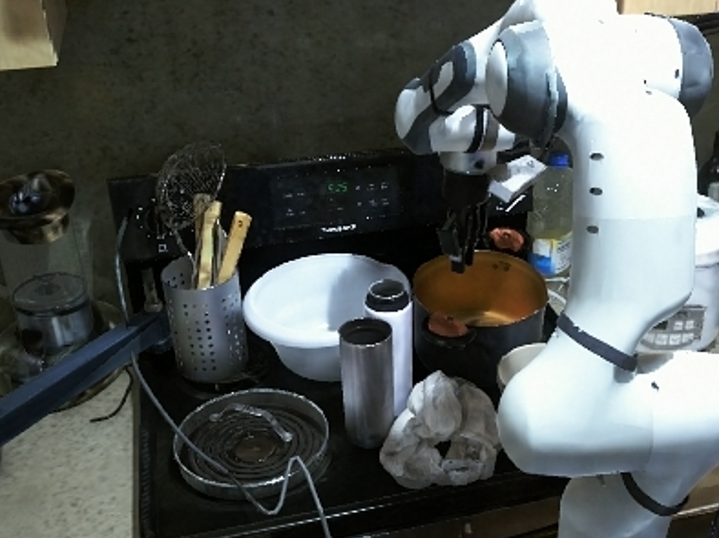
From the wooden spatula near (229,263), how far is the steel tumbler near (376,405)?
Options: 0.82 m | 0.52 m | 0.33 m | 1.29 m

0.33 m

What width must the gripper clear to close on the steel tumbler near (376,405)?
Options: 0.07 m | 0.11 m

0.07 m

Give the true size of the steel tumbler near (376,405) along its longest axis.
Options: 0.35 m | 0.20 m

0.20 m

